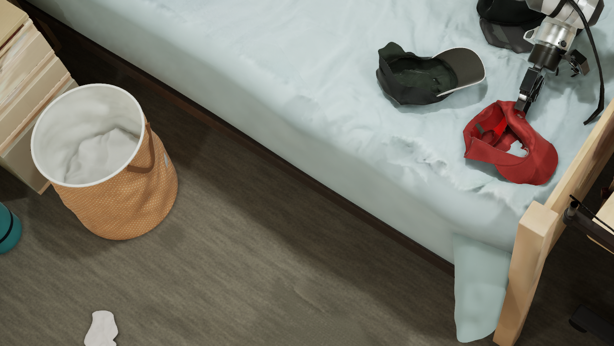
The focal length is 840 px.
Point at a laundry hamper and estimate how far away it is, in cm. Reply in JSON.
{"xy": [100, 140], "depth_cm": 301.9}
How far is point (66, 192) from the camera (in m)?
2.734
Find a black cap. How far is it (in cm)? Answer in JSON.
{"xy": [449, 76], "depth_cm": 223.2}
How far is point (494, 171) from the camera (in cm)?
208.1
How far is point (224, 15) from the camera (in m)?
2.390
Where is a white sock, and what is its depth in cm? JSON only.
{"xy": [99, 327], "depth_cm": 288.9}
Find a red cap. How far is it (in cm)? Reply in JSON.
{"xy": [541, 163], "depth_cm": 203.8}
